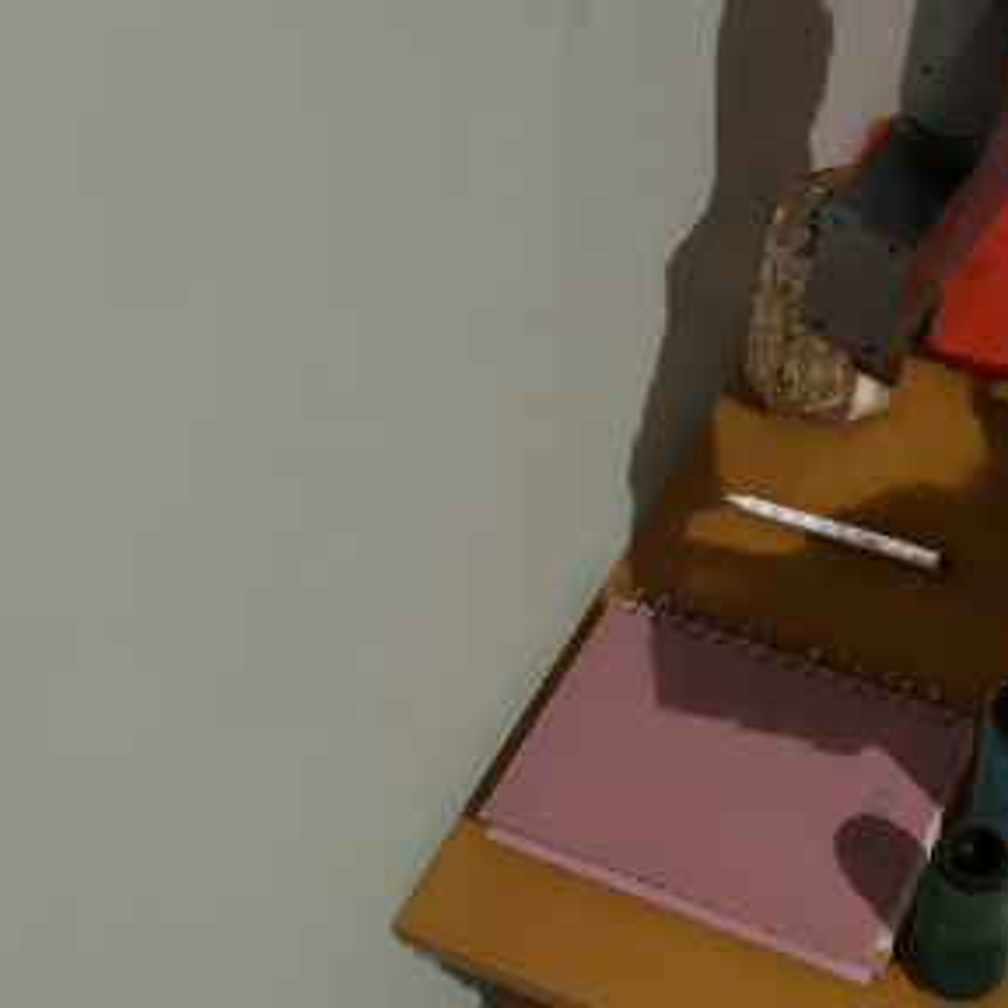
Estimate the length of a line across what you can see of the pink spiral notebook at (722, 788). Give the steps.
Actual size ≈ 15.0 cm
Endpoints: (676, 909), (779, 644)
Size in the image = sqrt((779 - 676)^2 + (909 - 644)^2) = 284 px
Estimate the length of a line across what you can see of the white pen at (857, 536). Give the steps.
Actual size ≈ 12.5 cm
Endpoints: (728, 496), (937, 561)
Size in the image = sqrt((937 - 728)^2 + (561 - 496)^2) = 219 px
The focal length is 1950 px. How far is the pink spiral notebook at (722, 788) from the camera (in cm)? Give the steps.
Distance from the camera = focal length * actual size / size in the image = 1950 * 15.0 / 284 = 103.0 cm
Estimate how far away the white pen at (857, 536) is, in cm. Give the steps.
Distance from the camera = focal length * actual size / size in the image = 1950 * 12.5 / 219 = 111.3 cm
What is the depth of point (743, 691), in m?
0.995
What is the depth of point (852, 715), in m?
0.985
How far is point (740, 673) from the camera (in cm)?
100.2
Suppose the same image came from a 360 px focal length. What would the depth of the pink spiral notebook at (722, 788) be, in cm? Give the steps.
Distance from the camera = focal length * actual size / size in the image = 360 * 15.0 / 284 = 19.0 cm
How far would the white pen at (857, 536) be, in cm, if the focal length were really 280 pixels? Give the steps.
Distance from the camera = focal length * actual size / size in the image = 280 * 12.5 / 219 = 16.0 cm
